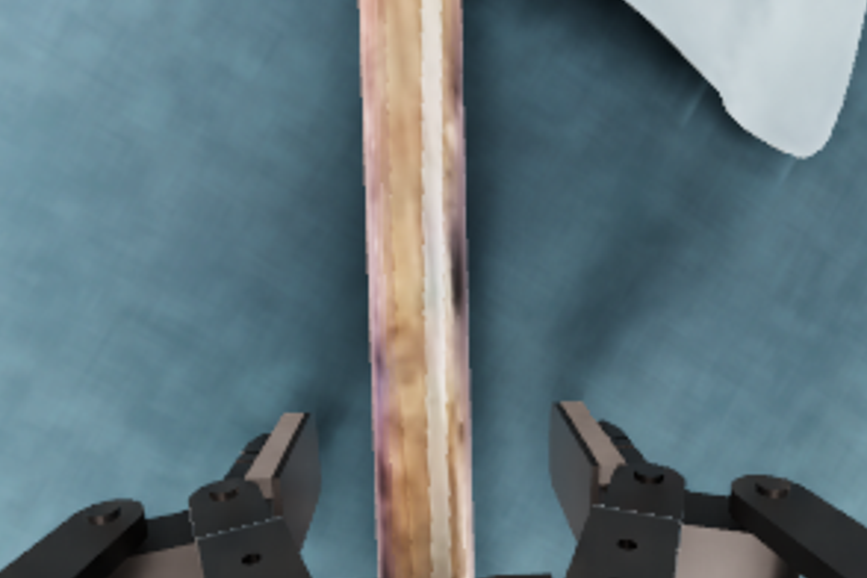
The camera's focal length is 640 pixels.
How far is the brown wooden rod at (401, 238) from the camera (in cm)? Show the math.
Real size ≈ 2.3 cm
Edge pixels: (366, 240), (465, 237)
Size in pixels = √((465 − 366)² + (240 − 237)²) = 99 px
Distance = focal length × real size ÷ size in pixels = 640 × 2.3 ÷ 99 = 14.9 cm
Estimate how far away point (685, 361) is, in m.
0.179
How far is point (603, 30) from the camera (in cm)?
17.0
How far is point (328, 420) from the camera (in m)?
0.167
